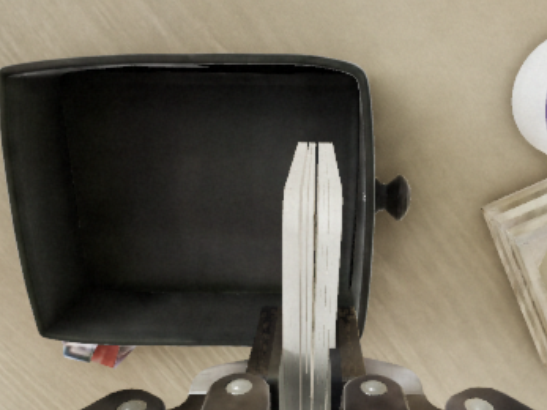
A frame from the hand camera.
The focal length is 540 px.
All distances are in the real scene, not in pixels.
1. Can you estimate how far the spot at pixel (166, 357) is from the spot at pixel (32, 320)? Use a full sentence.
Going straight from the spot at pixel (32, 320) to the spot at pixel (166, 357) covers 87 millimeters.
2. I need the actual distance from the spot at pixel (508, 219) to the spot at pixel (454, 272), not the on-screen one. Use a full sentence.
distance from the spot at pixel (508, 219) to the spot at pixel (454, 272) is roughly 59 millimeters
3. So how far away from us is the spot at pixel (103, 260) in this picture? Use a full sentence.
Measured from the camera, the spot at pixel (103, 260) is 327 millimeters away.
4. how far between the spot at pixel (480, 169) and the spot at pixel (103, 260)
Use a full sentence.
The 3D distance between the spot at pixel (480, 169) and the spot at pixel (103, 260) comes to 227 millimeters.
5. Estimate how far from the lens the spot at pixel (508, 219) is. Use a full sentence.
The spot at pixel (508, 219) lies at roughly 267 millimeters from the camera.
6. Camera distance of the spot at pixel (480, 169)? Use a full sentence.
The distance between the lens and the spot at pixel (480, 169) is 299 millimeters.
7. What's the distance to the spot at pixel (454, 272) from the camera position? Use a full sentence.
In camera coordinates, the spot at pixel (454, 272) has a depth of 315 millimeters.
